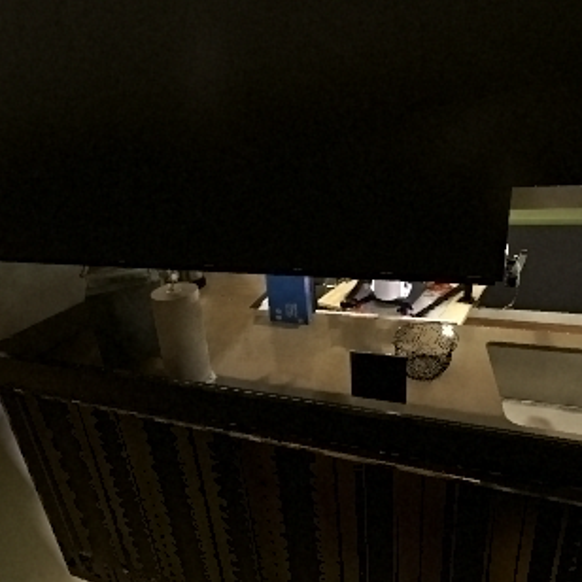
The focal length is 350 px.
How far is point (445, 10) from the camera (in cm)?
51.4
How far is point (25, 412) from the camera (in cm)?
120.0
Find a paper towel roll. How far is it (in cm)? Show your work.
Location: (178, 354)
Edges: (159, 337), (203, 330)
Span in pixels = √((203 − 159)² + (337 − 330)²) = 45 px
Physical span ≈ 12.1 cm
Distance from the camera = focal length × physical span / span in pixels = 350 × 12.1 / 45 = 94.1 cm
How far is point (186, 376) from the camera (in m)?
1.025
